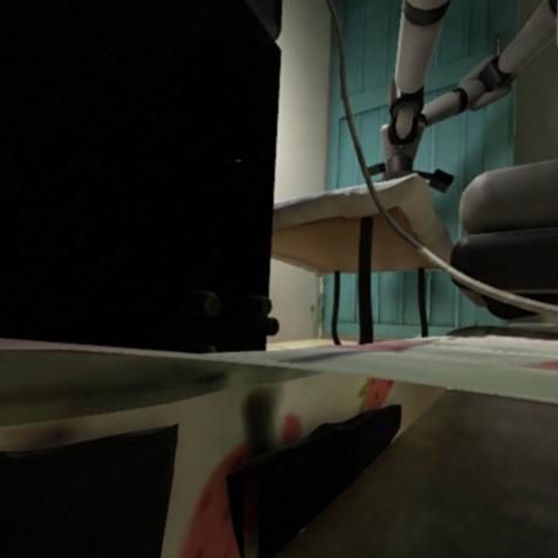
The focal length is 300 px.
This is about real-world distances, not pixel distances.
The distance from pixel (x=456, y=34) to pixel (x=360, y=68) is 14.6 inches.
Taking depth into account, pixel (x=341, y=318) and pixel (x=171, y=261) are 44.8 inches apart.
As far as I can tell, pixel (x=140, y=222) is 6.9 inches from the camera.
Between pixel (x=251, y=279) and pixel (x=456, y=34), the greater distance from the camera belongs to pixel (x=456, y=34).
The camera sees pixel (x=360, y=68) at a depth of 53.6 inches.
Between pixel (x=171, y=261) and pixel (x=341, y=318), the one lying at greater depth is pixel (x=341, y=318).
